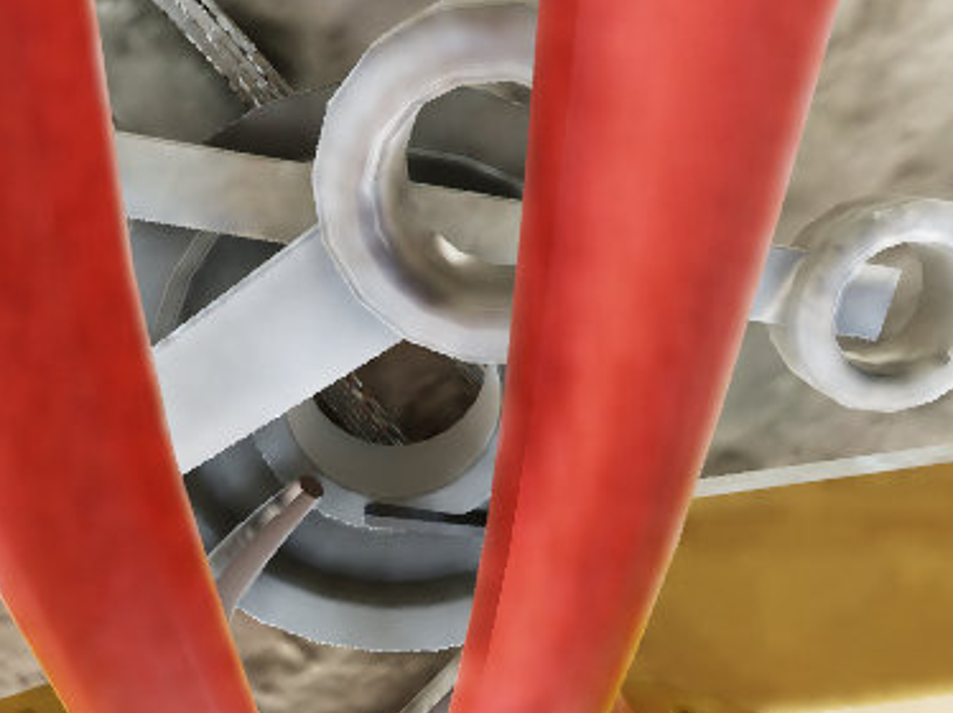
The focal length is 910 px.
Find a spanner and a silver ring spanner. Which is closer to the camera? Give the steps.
Spanner: at (801, 276), depth ≈ 16.5 cm
Silver ring spanner: at (370, 304), depth ≈ 13.5 cm
Compare the depths: 13.5 < 16.5
Closer to the camera: silver ring spanner
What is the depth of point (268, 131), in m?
0.17
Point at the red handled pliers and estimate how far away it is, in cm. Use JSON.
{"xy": [118, 597], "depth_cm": 5.9}
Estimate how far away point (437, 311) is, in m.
0.13
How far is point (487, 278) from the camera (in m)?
0.14
